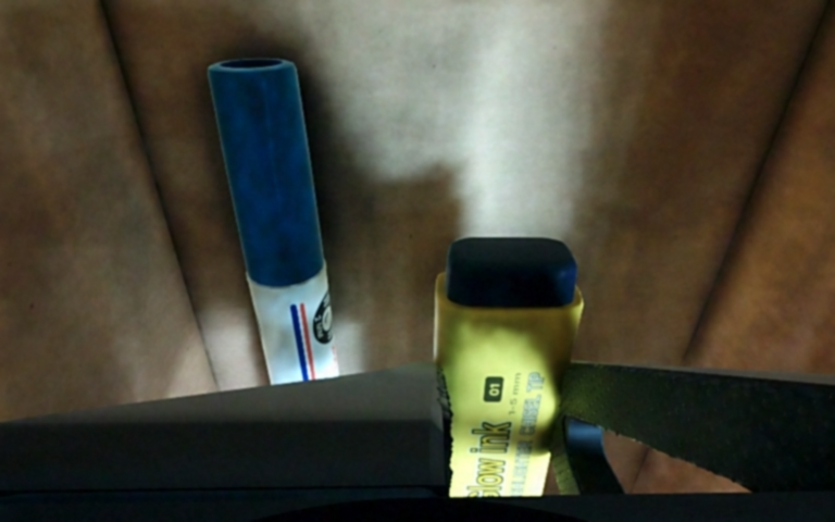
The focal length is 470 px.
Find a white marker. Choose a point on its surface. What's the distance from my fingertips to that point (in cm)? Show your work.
Where the fingertips would meet: at (489, 392), depth ≈ 9.5 cm
White marker: at (296, 356), depth ≈ 9.9 cm
Ahead = object depth - fingertip depth = 9.9 - 9.5 = 0.4 cm
Right of the fingertips ≈ -4.0 cm
Down from the fingertips ≈ -0.7 cm
Total distance = √(ahead² + right² + down²) = √(0.4² + (-4.0)² + (-0.7)²) = 4.1 cm
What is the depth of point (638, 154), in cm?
9.7
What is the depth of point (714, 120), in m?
0.094
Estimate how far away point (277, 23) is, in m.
0.081
